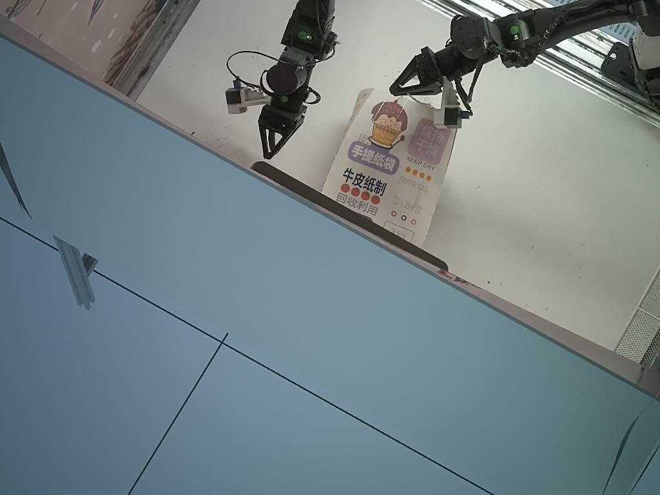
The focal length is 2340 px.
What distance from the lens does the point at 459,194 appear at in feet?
14.778

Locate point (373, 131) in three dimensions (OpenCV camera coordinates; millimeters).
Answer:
(81, -216, 4343)

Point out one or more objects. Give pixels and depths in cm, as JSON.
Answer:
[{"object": "white wire mesh basket", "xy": [655, 274], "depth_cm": 407.6}]

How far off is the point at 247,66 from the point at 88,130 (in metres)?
0.851

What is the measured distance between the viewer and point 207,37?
15.109 ft

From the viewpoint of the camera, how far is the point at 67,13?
4098mm

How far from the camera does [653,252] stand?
4.468 meters

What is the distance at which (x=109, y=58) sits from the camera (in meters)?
4.487

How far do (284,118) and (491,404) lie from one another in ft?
2.417

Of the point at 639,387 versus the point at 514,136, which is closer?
the point at 639,387

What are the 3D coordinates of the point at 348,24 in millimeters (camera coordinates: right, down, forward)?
(36, -439, 4614)

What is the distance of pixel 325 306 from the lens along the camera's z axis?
395.7 centimetres

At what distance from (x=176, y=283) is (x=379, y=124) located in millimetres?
483

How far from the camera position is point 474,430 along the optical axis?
416.2cm

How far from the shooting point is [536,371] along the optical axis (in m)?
3.629

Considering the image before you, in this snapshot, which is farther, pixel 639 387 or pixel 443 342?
pixel 443 342

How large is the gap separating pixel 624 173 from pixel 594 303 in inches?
10.59
